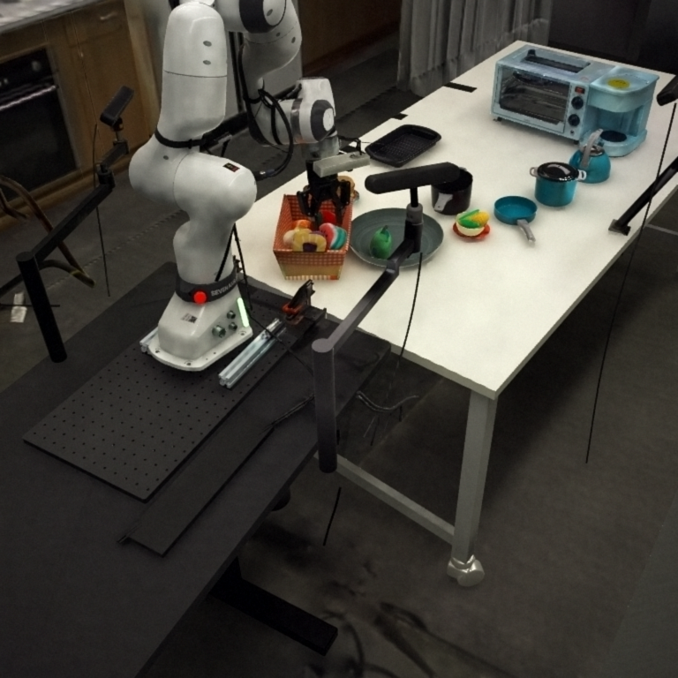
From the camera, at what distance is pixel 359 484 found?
2.210m

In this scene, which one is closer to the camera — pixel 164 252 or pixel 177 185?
pixel 177 185

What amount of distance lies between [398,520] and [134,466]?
3.535 ft

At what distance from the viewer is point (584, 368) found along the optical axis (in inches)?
109.32

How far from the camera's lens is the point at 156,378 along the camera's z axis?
159.1cm

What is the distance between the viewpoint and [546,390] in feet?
8.840

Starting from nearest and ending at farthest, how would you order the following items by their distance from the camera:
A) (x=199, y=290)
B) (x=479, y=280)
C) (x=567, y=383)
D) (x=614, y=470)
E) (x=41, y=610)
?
1. (x=41, y=610)
2. (x=199, y=290)
3. (x=479, y=280)
4. (x=614, y=470)
5. (x=567, y=383)

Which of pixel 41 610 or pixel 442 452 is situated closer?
pixel 41 610

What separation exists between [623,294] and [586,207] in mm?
1084

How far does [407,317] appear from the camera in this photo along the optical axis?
70.48 inches

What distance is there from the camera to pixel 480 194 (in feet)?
7.232

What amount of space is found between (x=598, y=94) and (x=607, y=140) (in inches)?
5.91

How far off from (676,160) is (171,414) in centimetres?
133.6

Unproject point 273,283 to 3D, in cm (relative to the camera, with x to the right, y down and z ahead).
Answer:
(-16.0, -13.4, 190.1)

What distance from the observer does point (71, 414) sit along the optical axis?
1517 mm

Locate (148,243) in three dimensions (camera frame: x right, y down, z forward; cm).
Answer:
(-84.0, -42.3, 344.6)

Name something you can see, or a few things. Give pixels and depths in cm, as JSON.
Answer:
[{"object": "light blue toaster oven", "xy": [621, 106], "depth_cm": 224.7}, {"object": "blue toy frying pan", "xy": [511, 206], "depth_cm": 214.8}, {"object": "black baking tray", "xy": [415, 144], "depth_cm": 244.0}, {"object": "blue pot", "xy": [555, 195], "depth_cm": 210.8}, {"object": "blue kettle", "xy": [598, 171], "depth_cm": 221.4}, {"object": "melon", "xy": [332, 237], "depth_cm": 183.9}]

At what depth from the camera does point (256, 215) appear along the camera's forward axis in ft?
7.035
